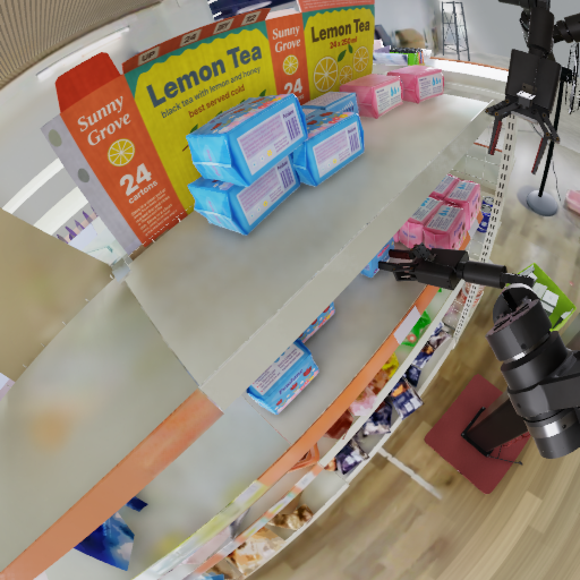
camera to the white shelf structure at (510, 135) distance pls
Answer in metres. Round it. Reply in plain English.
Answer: It's about 0.59 metres away.
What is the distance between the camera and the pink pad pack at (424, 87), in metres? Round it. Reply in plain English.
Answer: Maybe 0.59 metres.
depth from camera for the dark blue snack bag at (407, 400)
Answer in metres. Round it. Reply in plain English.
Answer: Maybe 1.23 metres.
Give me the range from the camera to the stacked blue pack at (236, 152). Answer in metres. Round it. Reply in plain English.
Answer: About 0.33 metres from the camera.
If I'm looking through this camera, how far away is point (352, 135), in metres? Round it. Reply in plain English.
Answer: Roughly 0.46 metres.
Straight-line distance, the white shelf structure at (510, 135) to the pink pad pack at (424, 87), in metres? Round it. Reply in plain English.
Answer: The distance is about 0.27 metres.
